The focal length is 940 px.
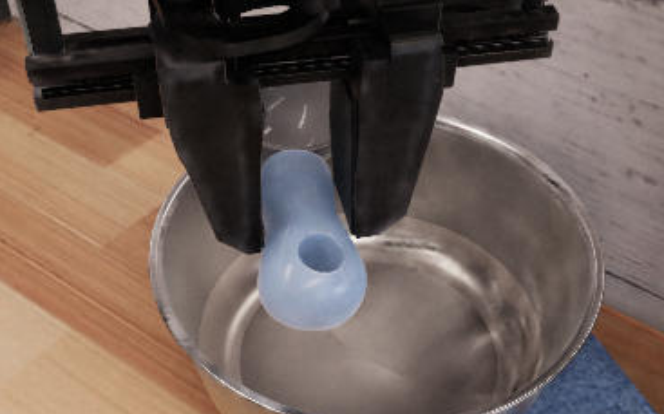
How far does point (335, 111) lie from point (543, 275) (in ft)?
0.320

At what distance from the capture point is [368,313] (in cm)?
28.7

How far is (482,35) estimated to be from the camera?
0.185 meters

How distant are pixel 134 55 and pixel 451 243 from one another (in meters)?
0.151

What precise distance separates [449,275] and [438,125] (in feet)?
0.161

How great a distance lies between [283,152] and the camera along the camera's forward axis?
216 millimetres

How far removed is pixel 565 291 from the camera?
0.254 metres

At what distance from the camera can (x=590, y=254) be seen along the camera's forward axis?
9.49 inches

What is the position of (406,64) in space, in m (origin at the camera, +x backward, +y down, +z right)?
(-0.176, -0.026, 0.014)

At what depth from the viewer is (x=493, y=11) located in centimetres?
18.6

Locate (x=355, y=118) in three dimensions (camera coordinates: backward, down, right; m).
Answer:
(-0.183, -0.017, 0.005)

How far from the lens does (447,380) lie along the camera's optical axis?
26.9cm

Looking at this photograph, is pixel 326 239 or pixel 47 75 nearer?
pixel 47 75

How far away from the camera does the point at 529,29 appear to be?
0.612ft

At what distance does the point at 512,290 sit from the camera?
284 mm

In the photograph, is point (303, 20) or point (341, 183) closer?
point (303, 20)

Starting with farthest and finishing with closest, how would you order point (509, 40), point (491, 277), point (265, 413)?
1. point (491, 277)
2. point (265, 413)
3. point (509, 40)

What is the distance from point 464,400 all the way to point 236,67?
0.432 feet

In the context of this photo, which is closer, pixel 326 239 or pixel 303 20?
pixel 303 20

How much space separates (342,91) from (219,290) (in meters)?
0.111

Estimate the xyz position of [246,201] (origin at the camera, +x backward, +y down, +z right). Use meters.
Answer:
(-0.191, -0.001, -0.017)

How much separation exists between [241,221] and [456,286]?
0.386 ft

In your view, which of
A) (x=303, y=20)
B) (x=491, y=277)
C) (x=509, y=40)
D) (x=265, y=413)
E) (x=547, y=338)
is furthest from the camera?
(x=491, y=277)
